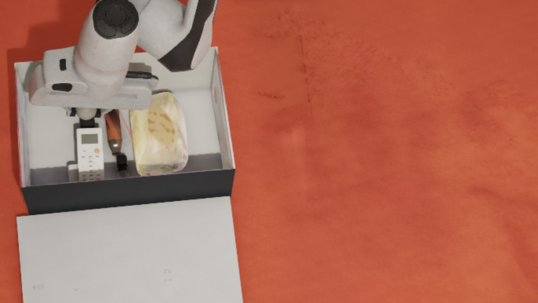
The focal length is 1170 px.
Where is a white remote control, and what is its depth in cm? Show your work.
Location: (95, 166)
Edges: (77, 154), (103, 153)
Span in pixels = √((103 - 77)² + (154 - 153)²) = 26 px
Actual span ≈ 4.3 cm
Distance = focal length × actual span / span in pixels = 1170 × 4.3 / 26 = 193.5 cm
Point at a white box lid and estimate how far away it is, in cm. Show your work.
Location: (121, 264)
Edges: (22, 288), (238, 263)
Span in pixels = √((238 - 22)² + (288 - 263)²) = 217 px
Actual span ≈ 35.3 cm
Distance = focal length × actual span / span in pixels = 1170 × 35.3 / 217 = 190.3 cm
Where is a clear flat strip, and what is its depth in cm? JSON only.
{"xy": [125, 140], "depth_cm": 203.5}
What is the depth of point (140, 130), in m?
2.02
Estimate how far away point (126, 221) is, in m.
1.96
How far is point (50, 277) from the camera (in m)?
1.91
